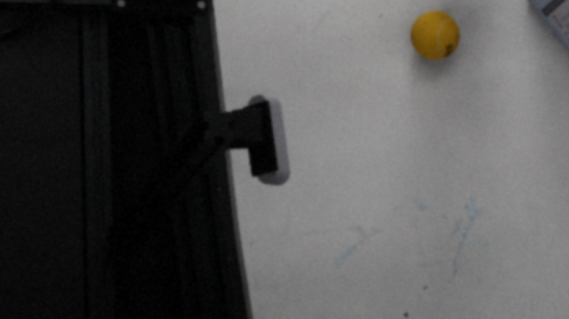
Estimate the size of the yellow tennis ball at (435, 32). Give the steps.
True span ≈ 5.7 cm
Endpoints: (435, 10), (435, 59)
Span in pixels = 59 - 10 = 49 px
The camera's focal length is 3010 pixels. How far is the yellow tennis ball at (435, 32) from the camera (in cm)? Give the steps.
Depth = focal length * true span / span in pixels = 3010 * 5.7 / 49 = 350.1 cm
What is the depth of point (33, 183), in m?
3.40
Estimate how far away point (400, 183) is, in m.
3.50
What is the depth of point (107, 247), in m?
3.40
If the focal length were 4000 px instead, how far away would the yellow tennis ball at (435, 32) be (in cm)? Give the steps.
Depth = focal length * true span / span in pixels = 4000 * 5.7 / 49 = 465.3 cm
